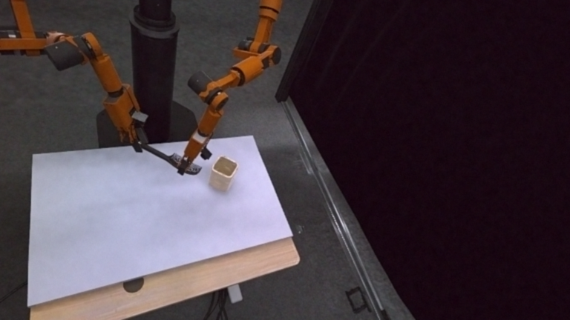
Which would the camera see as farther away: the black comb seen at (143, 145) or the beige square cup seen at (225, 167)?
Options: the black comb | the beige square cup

the beige square cup

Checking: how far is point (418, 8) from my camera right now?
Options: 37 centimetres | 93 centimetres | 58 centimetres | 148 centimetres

148 centimetres

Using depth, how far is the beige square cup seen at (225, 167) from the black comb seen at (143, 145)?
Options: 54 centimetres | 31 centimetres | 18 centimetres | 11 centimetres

31 centimetres

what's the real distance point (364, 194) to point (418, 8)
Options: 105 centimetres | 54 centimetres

105 centimetres

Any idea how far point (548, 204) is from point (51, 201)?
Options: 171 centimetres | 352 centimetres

171 centimetres

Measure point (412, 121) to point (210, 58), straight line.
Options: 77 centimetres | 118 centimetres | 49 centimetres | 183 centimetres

183 centimetres

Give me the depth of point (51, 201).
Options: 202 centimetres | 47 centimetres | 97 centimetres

97 centimetres

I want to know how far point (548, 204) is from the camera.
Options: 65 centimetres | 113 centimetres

113 centimetres

